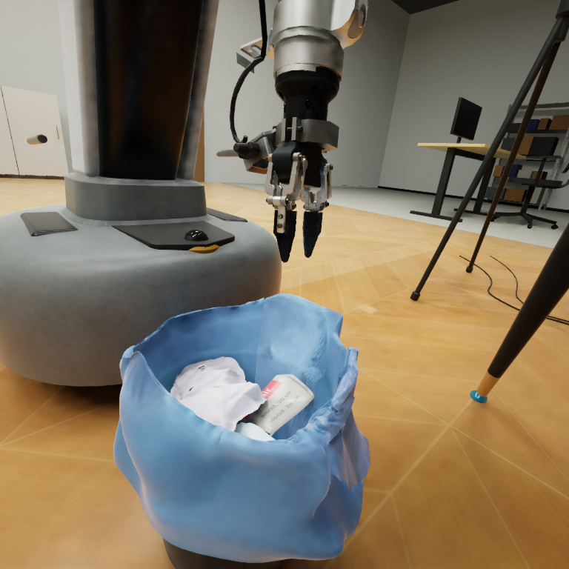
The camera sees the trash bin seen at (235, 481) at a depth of 21.0cm.
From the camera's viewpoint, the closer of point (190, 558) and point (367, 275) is point (190, 558).
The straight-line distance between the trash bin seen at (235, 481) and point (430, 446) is 42.0cm.
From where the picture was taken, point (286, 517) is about 20.6cm away.
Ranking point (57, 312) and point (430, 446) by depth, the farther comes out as point (430, 446).
